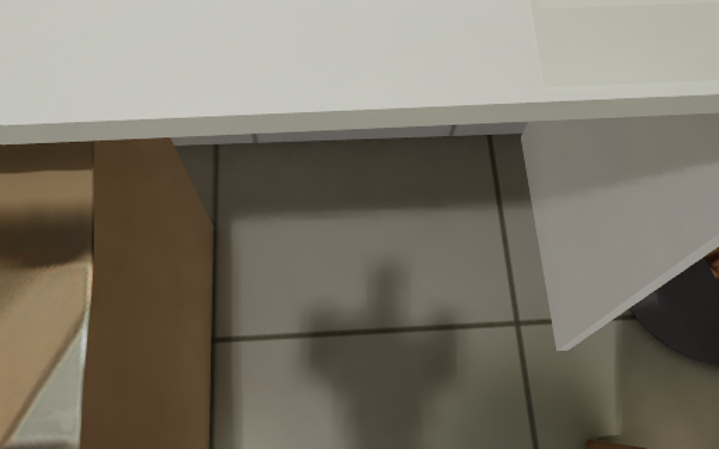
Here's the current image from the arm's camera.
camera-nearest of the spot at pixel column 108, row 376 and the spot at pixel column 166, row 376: the spot at pixel column 108, row 376
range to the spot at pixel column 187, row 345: 0.891 m
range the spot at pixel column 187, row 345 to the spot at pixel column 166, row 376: 0.117 m
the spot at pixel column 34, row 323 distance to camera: 0.400 m
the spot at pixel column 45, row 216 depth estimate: 0.425 m
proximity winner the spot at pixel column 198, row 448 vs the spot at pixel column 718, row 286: the spot at pixel column 198, row 448
